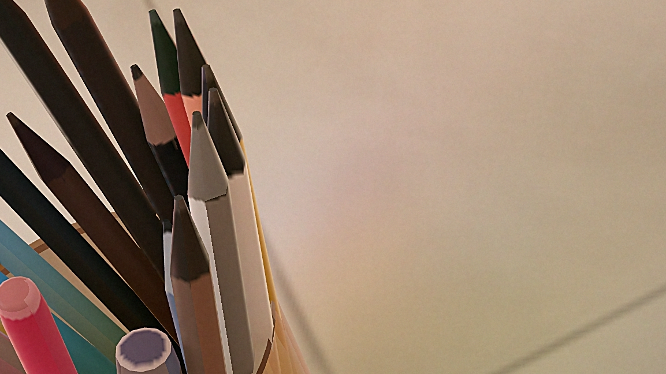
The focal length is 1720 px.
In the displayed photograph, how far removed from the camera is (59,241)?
391 millimetres

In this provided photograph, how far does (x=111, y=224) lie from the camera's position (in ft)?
1.29

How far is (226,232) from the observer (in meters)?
0.32

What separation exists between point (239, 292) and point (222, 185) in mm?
26

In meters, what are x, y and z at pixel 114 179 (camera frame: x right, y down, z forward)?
(-0.048, -0.002, 0.383)

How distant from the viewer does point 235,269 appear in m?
0.33

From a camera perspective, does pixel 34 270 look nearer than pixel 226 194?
No

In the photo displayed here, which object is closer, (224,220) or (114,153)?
(224,220)

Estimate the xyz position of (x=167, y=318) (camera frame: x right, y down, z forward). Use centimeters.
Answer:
(-3.9, 3.1, 40.5)

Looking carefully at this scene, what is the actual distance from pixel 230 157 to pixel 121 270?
3.16 inches

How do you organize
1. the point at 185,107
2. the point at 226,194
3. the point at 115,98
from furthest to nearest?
the point at 115,98 > the point at 185,107 > the point at 226,194

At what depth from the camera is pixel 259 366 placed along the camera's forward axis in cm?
34.8

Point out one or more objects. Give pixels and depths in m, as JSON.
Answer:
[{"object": "pink pencil", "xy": [13, 294], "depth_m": 0.289}, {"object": "dark brown pencil", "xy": [67, 193], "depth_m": 0.385}, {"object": "black pencil", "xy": [27, 44], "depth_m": 0.366}]

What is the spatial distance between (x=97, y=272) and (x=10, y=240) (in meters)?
0.02

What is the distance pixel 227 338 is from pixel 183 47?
58mm

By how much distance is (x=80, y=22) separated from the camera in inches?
14.26

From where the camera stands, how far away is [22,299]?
289 mm

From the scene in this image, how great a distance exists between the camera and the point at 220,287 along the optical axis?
1.084ft
